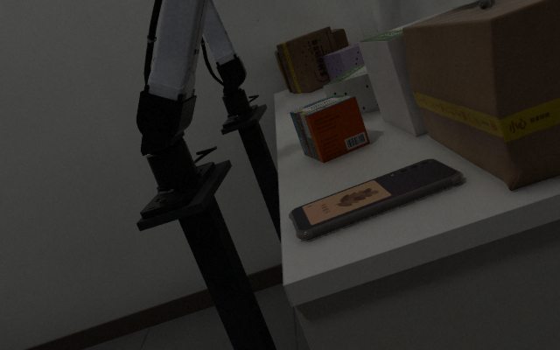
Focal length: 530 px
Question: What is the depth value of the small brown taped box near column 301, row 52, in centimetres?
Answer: 151

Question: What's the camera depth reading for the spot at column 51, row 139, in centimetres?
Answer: 191

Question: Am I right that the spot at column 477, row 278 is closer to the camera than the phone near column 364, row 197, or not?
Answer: Yep

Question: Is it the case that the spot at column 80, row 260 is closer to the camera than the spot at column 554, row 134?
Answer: Nope

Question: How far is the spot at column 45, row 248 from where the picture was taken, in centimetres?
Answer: 201

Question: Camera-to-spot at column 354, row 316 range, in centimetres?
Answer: 44

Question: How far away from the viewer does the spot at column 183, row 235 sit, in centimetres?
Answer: 201

